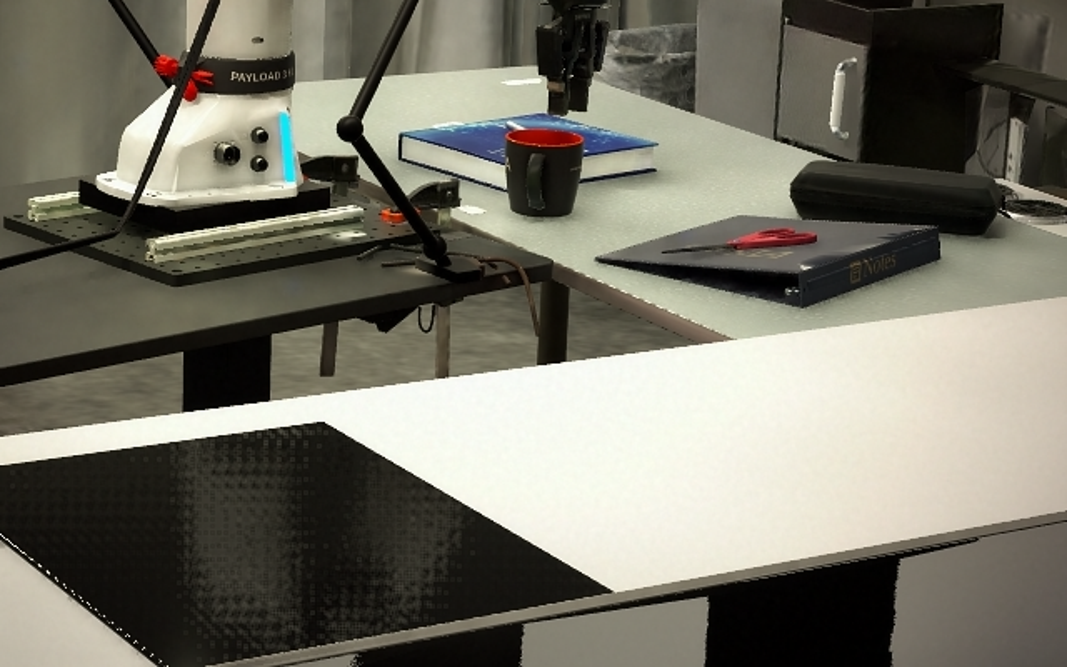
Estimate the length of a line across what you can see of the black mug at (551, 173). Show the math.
Real size ≈ 8.3 cm
Edges: (505, 173), (579, 173)
Size in the image = 579 − 505 = 74 px
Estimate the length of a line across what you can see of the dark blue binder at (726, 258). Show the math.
Real size ≈ 32.3 cm
Edges: (610, 252), (911, 269)
Size in the image = √((911 − 610)² + (269 − 252)²) = 301 px
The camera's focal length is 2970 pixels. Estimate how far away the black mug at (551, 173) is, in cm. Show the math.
Depth = focal length × real size ÷ size in the image = 2970 × 8.3 ÷ 74 = 333.1 cm
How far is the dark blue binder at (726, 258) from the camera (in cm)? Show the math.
Depth = focal length × real size ÷ size in the image = 2970 × 32.3 ÷ 301 = 318.7 cm
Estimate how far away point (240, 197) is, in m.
3.078
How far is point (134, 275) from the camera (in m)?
2.981
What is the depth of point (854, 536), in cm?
196.7
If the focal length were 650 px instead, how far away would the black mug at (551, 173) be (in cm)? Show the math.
Depth = focal length × real size ÷ size in the image = 650 × 8.3 ÷ 74 = 72.9 cm
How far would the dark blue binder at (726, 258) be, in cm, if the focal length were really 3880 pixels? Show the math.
Depth = focal length × real size ÷ size in the image = 3880 × 32.3 ÷ 301 = 416.4 cm
